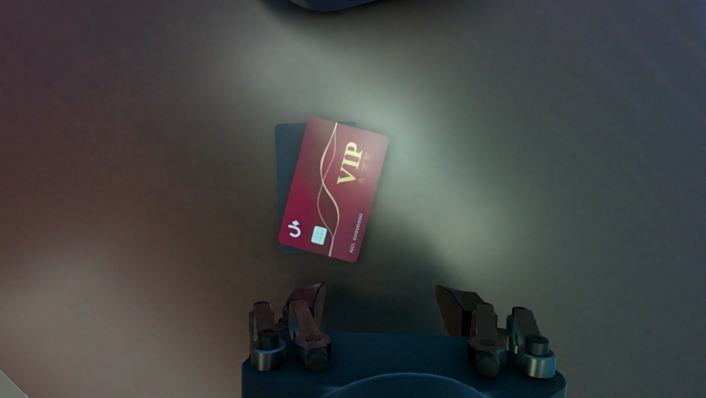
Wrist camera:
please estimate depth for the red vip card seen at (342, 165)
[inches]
10.3 inches
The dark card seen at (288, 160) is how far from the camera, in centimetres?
26.5 centimetres
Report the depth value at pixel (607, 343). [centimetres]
27.3 centimetres
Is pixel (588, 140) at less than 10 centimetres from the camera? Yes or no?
no
